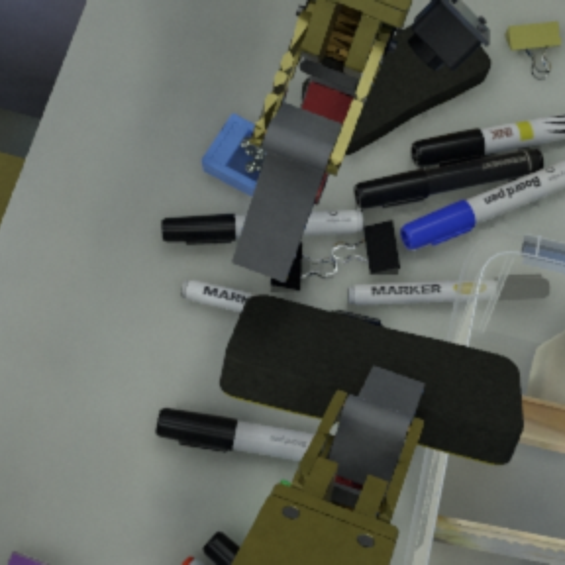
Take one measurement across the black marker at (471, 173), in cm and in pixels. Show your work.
Real size ~ 8.3 cm
Endpoints: (429, 182), (543, 159)
Size in the image = sqrt((543 - 429)**2 + (182 - 159)**2) = 116 px
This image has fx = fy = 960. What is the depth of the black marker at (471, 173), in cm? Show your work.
Distance = focal length * real size / size in the image = 960 * 8.3 / 116 = 68.7 cm
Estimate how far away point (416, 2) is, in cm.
72.0
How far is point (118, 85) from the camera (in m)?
0.679
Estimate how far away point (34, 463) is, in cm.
59.1
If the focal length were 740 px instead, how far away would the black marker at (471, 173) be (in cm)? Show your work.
Distance = focal length * real size / size in the image = 740 * 8.3 / 116 = 52.9 cm
